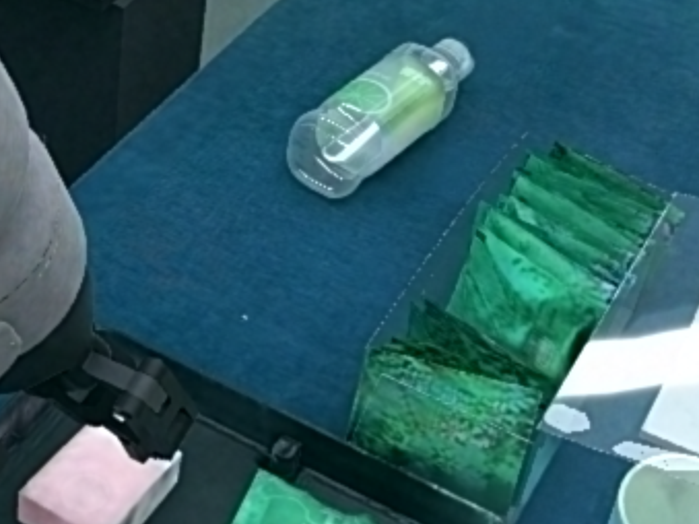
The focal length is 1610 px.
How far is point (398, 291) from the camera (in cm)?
104.6
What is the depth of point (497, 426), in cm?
86.9
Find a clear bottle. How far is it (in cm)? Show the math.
Location: (324, 161)
Endpoints: (346, 85), (398, 152)
Size in pixels = sqrt((398 - 346)^2 + (152 - 85)^2) = 85 px
Physical size: about 5.9 cm
Depth = focal length * physical size / size in pixels = 1610 * 5.9 / 85 = 111.8 cm
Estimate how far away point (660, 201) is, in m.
1.022
